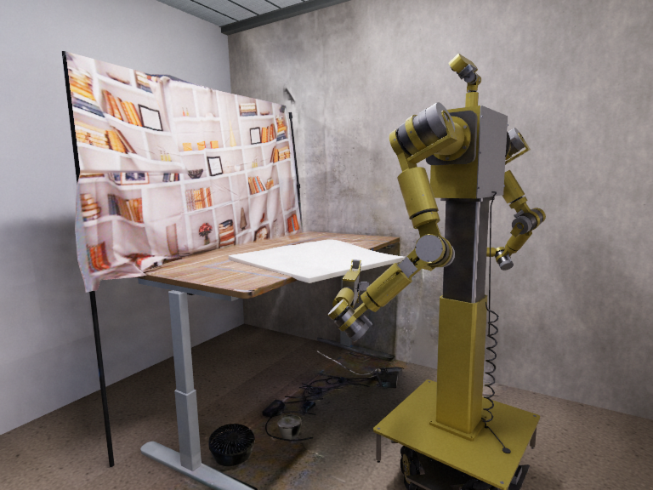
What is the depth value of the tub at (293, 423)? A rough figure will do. 2.0 m
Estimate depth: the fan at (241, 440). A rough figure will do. 1.8 m
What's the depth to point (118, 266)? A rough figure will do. 1.7 m
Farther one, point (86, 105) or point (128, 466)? point (128, 466)
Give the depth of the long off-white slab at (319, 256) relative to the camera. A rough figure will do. 1.9 m
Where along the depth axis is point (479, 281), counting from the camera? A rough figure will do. 1.4 m
